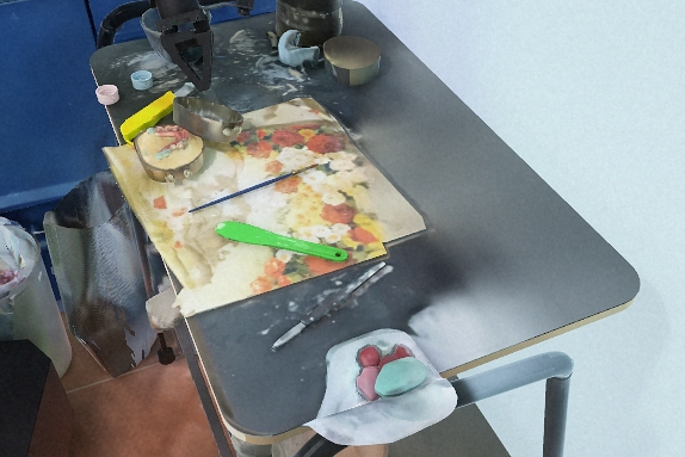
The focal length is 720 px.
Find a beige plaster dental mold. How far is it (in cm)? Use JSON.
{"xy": [170, 162], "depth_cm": 94.0}
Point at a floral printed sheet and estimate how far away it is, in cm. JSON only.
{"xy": [270, 149], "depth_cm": 100.7}
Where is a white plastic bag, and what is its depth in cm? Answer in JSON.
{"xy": [349, 421], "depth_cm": 66.3}
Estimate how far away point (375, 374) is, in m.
0.717
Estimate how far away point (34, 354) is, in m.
1.573
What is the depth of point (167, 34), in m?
0.961
